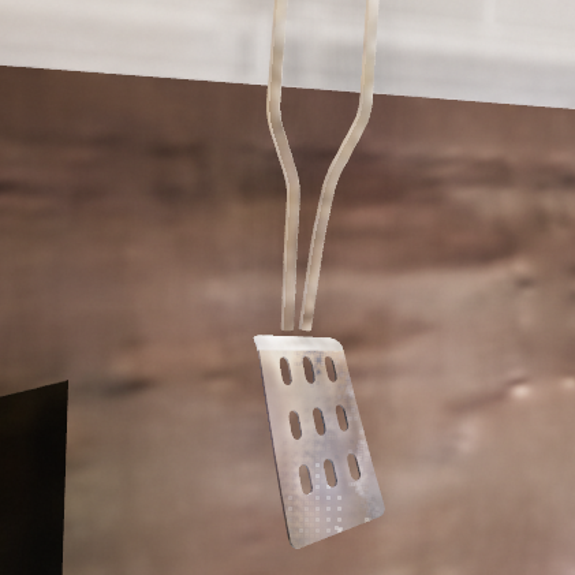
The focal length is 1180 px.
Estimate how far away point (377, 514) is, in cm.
24.7
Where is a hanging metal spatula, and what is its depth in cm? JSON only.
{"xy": [307, 527], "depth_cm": 22.8}
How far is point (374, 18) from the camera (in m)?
0.24
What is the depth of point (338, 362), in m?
0.25
